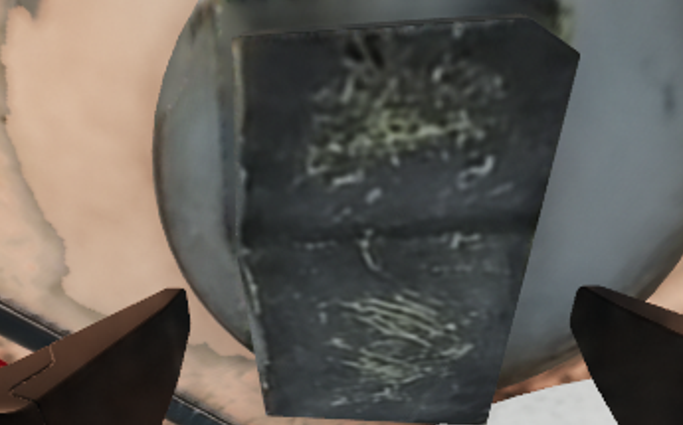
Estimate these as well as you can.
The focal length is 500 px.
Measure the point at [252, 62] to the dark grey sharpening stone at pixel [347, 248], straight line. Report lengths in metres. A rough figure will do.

0.04

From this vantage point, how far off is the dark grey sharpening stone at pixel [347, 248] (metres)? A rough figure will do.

0.12

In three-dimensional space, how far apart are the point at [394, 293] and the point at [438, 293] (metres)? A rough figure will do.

0.01

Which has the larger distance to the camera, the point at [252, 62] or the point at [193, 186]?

point at [193, 186]

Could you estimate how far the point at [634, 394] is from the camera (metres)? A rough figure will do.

0.09

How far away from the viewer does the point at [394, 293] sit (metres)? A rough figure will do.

0.12

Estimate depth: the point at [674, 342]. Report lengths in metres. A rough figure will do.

0.08

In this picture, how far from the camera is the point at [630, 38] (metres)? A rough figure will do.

0.11

